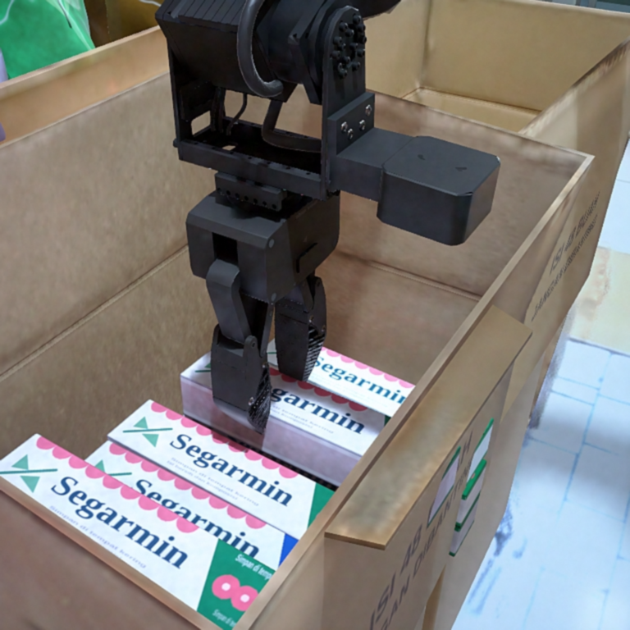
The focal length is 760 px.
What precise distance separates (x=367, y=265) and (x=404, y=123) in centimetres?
13.3

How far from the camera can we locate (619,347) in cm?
163.6

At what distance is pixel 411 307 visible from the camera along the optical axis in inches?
24.52

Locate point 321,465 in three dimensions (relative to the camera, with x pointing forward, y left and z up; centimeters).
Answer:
(50.0, -0.4, -9.9)

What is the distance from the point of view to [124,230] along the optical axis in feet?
1.846

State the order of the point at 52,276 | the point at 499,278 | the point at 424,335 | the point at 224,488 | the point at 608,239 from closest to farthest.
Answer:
the point at 499,278, the point at 224,488, the point at 52,276, the point at 424,335, the point at 608,239

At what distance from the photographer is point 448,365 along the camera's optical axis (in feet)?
1.077

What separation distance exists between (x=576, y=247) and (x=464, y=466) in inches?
14.09

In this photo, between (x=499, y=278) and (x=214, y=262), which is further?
(x=214, y=262)

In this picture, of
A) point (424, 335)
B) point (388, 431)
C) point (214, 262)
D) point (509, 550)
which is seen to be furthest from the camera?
point (509, 550)

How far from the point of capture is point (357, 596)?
0.349m

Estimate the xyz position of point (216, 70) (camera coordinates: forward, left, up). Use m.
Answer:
(0.383, 0.050, 0.124)

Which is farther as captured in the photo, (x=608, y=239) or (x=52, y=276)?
(x=608, y=239)

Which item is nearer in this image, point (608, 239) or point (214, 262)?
point (214, 262)

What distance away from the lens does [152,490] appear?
0.475 meters

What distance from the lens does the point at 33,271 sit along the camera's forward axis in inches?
19.58

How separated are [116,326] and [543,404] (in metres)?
1.092

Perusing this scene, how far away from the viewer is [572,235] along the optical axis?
75.0 centimetres

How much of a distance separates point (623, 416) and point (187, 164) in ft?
3.783

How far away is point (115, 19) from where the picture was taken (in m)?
0.593

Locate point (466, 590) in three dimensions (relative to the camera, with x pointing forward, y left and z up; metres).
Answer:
(1.114, -0.222, -0.404)

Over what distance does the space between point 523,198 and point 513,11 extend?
44.7cm

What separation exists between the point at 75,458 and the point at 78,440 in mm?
164
